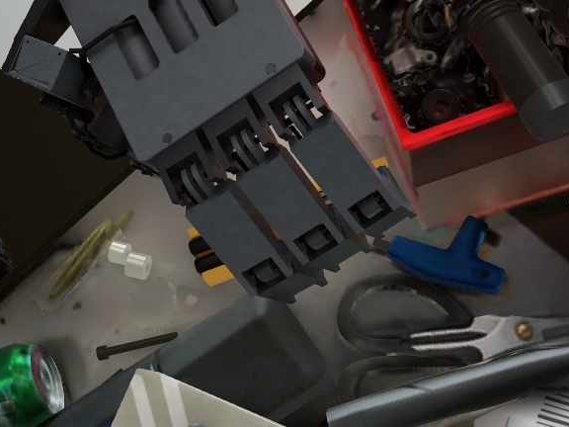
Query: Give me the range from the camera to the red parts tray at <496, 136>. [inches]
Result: 22.1
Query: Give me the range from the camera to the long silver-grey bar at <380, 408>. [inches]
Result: 19.5
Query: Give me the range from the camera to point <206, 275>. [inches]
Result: 24.2
